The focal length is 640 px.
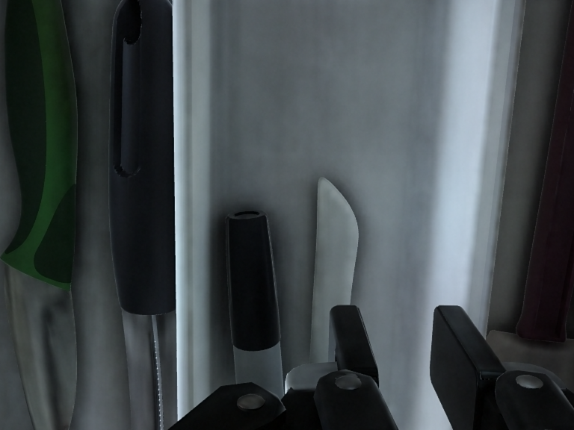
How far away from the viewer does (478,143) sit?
0.658 ft

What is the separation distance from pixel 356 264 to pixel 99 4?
0.442 feet

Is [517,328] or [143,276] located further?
[517,328]

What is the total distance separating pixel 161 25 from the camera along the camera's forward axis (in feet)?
0.68

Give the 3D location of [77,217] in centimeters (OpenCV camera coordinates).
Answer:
(-8.0, 0.1, 24.4)

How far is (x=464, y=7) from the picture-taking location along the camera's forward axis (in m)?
0.21

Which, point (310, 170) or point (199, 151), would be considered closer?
point (199, 151)

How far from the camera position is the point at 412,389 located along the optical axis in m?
0.26

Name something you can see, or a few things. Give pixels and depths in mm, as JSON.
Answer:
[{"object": "green paring knife", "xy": [27, 292], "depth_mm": 245}, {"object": "marker", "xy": [249, 322], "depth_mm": 238}]

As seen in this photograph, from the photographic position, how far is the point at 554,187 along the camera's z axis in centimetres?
23.7

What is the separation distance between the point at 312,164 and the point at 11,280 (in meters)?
0.12

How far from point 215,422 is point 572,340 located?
0.640ft

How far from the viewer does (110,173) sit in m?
0.22

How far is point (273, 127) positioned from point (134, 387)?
0.11m

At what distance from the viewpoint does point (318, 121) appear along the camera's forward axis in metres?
0.24

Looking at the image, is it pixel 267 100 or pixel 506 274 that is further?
pixel 506 274

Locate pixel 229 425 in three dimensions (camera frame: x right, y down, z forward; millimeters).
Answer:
(-10, 35, 108)

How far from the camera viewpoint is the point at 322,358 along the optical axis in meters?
0.26
